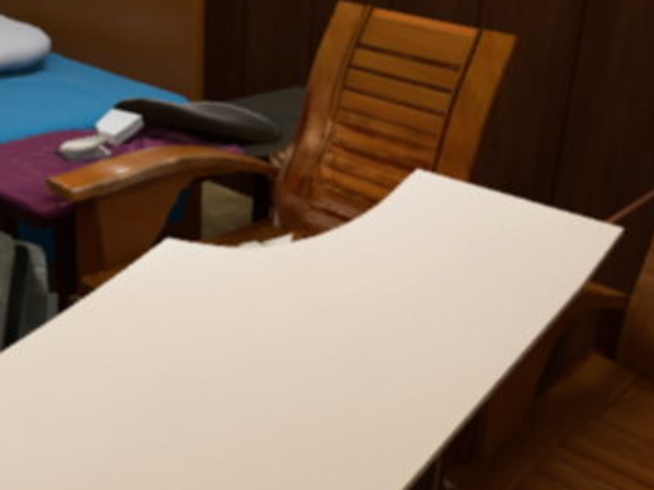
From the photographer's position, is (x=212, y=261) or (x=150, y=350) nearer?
(x=150, y=350)

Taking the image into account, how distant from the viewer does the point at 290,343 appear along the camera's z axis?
124.7 cm

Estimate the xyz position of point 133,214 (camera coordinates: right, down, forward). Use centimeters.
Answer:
(-39.8, -6.6, 184.8)

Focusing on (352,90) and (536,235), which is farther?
(352,90)

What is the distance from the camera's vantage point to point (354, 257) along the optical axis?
1413 millimetres

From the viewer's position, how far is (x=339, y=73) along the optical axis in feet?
6.770

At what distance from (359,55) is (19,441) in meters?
1.223

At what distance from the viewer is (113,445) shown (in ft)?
3.633

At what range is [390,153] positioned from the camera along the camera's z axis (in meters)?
1.968

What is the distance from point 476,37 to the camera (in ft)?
6.116

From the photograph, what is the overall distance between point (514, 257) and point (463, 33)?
0.719 metres

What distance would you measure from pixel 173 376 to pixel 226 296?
0.180m

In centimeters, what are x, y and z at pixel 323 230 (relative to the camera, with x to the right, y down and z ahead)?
(-0.7, -3.6, 211.5)

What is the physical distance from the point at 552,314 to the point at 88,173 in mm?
987

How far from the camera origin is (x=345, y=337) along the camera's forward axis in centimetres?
125.0

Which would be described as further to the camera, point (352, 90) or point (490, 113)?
point (352, 90)

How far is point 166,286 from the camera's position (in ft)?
4.512
